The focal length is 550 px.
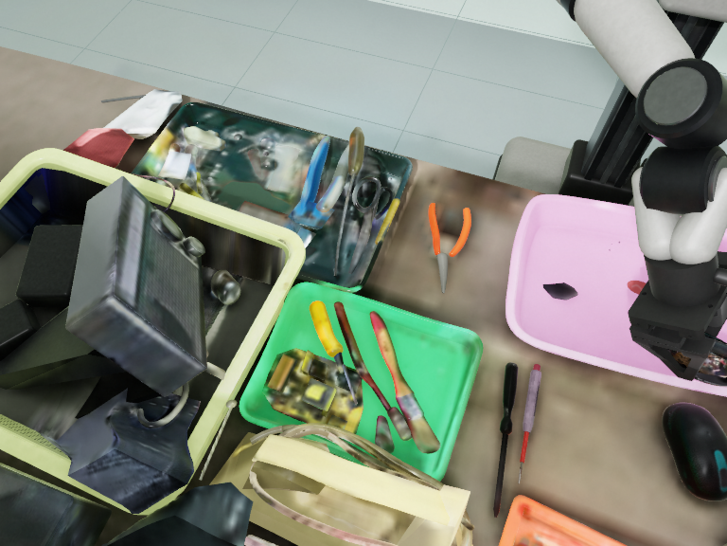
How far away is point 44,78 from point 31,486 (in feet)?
2.194

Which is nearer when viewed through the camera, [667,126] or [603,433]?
[667,126]

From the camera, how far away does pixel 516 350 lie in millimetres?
641

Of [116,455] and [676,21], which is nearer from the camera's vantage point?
[116,455]

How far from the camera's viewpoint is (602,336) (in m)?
0.646

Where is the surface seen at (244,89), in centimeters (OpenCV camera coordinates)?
(-40.0, -61.6, 186.8)

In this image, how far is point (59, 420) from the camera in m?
0.562

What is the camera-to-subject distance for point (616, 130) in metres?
1.150

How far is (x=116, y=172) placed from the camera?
26.01 inches

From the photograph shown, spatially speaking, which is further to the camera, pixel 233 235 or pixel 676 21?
pixel 676 21

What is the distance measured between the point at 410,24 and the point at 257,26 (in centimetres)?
56.2

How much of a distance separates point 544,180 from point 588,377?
0.877 metres

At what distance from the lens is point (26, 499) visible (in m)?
0.481

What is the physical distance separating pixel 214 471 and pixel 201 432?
9.4 centimetres

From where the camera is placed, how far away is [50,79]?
2.885 feet

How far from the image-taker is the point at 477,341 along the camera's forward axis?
622mm

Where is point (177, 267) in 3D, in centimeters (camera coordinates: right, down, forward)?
(-19.0, -0.5, 56.5)

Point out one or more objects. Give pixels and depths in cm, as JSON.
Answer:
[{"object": "blue handled pliers", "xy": [323, 209], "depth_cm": 70.4}, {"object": "light green basket", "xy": [278, 233], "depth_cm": 61.4}, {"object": "wooden paint brush", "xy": [409, 400], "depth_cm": 59.3}, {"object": "black computer mouse", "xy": [700, 474], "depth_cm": 53.6}, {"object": "dark handled scissors", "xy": [371, 216], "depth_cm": 71.0}, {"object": "dark grey radio", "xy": [153, 332], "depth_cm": 45.7}]
